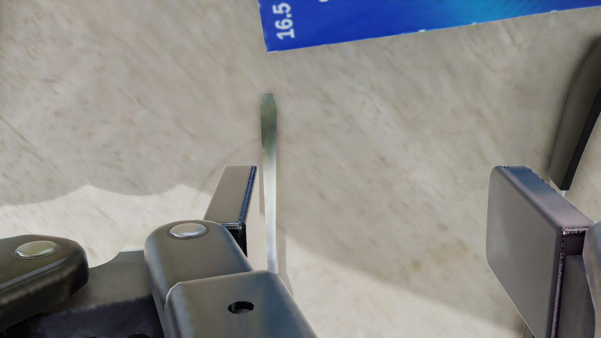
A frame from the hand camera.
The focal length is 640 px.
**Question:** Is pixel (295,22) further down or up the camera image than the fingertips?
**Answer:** Pixel (295,22) is further up in the camera image.

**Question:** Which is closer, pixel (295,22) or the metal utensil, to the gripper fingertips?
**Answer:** That's pixel (295,22).

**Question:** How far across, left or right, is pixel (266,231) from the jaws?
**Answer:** Estimate: 33 millimeters left.

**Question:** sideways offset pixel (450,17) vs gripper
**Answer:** 34 millimeters right.

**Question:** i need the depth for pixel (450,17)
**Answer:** 211 millimeters, roughly.

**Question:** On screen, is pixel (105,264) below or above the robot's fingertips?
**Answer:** Pixel (105,264) appears below the robot's fingertips in the photo.

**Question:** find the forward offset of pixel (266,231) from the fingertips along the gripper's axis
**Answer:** Estimated 177 millimeters.

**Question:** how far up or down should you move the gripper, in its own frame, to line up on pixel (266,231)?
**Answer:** The gripper should go 77 millimeters down.

